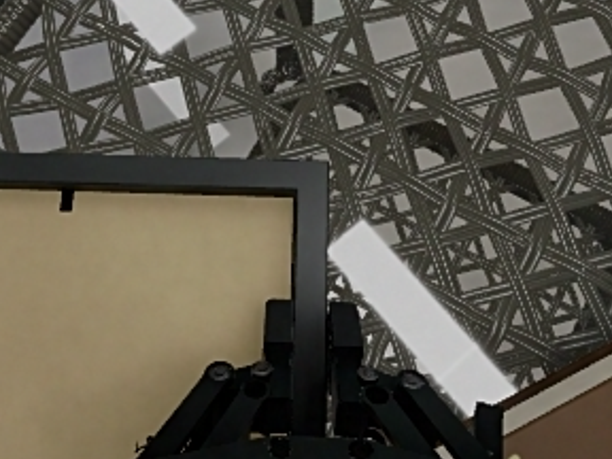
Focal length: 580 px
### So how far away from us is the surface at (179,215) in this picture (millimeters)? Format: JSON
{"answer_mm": 178}

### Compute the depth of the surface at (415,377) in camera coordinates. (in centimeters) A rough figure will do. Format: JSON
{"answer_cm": 14}

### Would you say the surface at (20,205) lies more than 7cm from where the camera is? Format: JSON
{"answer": true}

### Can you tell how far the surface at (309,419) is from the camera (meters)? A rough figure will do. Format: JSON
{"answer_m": 0.16}

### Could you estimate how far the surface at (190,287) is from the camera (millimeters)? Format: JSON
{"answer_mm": 173}

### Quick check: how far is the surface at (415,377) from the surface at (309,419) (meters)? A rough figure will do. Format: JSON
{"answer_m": 0.04}

